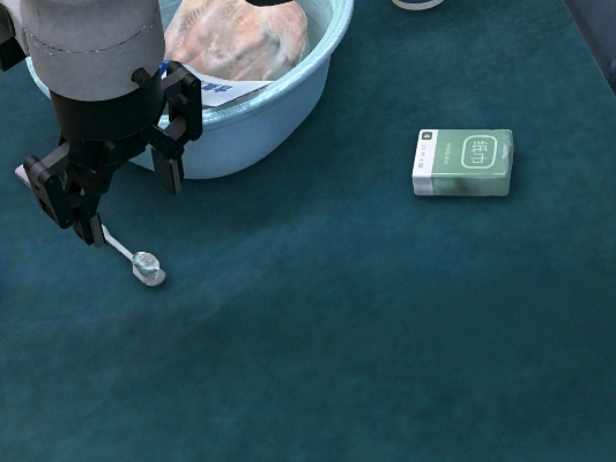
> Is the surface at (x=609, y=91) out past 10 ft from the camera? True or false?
False
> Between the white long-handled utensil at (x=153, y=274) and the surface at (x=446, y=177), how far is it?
About 0.8 ft
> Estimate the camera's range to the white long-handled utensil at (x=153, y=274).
About 4.5 ft
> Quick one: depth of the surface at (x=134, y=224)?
About 4.7 ft
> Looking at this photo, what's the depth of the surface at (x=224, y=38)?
About 4.7 ft
